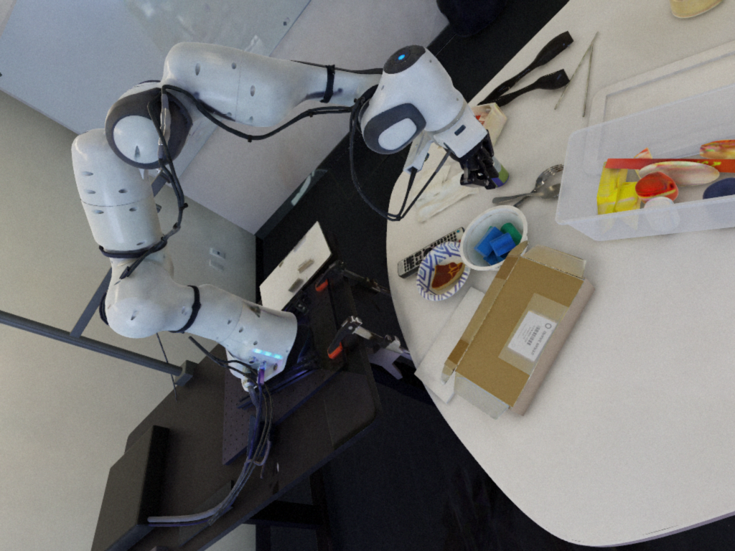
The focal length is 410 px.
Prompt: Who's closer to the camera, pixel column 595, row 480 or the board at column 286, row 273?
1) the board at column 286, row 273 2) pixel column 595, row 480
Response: 2

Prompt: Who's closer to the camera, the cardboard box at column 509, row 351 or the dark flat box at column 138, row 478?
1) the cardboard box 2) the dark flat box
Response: 1

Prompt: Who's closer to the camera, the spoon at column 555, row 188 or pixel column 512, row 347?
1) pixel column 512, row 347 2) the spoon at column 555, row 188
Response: 1

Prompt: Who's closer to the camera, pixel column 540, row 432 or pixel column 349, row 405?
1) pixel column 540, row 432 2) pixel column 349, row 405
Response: 1

